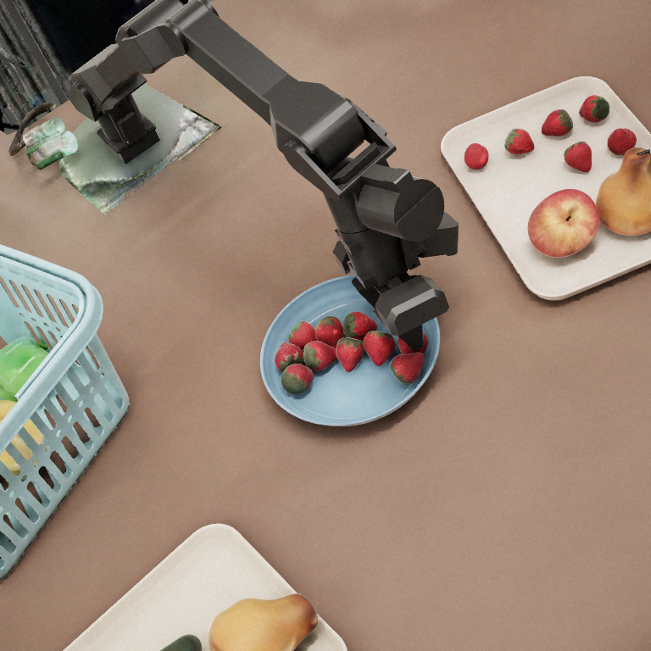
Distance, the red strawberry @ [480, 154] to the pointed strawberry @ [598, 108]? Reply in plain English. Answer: Around 15.1 cm, point to point.
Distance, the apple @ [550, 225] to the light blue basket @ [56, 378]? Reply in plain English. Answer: Around 53.8 cm, point to point.
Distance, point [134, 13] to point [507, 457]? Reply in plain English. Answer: Around 169.4 cm, point to point.
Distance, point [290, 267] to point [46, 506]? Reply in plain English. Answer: Around 39.1 cm, point to point.
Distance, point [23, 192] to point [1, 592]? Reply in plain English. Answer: Around 60.0 cm, point to point.
